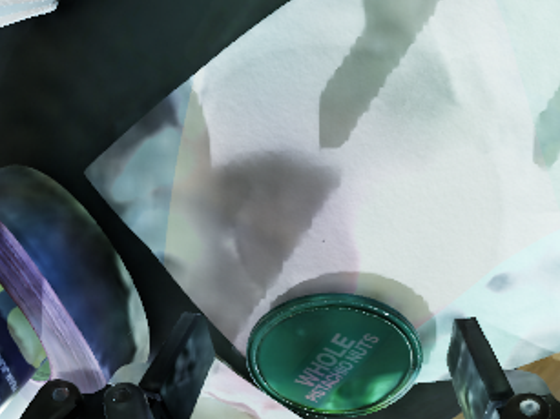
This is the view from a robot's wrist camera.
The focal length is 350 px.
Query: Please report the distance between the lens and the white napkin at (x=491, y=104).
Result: 110 mm
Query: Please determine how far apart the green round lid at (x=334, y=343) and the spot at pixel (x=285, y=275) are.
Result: 41 mm
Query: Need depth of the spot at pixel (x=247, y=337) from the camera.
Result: 167 mm
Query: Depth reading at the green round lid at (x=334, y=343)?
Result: 153 mm
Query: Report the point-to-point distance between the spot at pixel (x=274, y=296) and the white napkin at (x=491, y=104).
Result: 123 mm
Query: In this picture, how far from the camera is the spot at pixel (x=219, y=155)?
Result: 136 mm
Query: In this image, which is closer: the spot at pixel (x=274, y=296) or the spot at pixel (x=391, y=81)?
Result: the spot at pixel (x=391, y=81)
